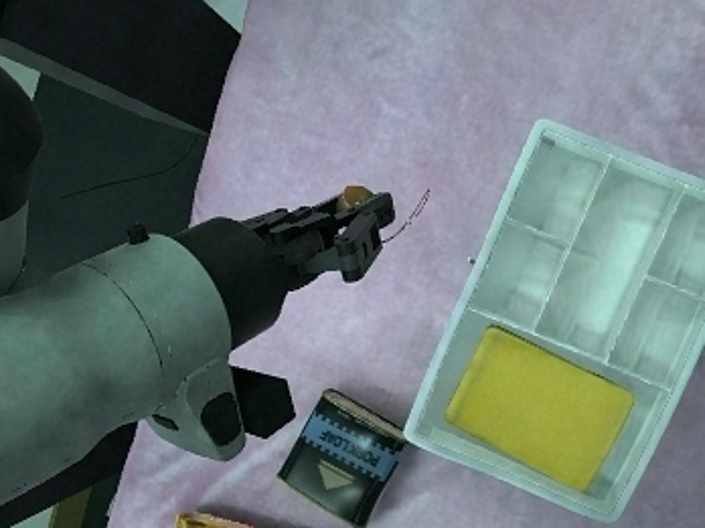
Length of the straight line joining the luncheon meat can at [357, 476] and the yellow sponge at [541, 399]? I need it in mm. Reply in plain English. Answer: roughly 261 millimeters
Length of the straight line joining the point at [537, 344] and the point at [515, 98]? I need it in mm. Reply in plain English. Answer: roughly 290 millimeters
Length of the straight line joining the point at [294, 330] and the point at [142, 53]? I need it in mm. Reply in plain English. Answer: roughly 341 millimeters
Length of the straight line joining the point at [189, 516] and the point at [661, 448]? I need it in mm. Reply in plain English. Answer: roughly 437 millimeters
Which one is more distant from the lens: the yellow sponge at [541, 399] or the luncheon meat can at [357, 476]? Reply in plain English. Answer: That would be the luncheon meat can.
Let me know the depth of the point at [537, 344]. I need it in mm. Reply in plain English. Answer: Close to 492 millimeters.
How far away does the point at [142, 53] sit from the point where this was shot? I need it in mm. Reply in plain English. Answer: The point at [142, 53] sits about 812 millimeters away.
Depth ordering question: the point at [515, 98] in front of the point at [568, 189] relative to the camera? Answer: No.
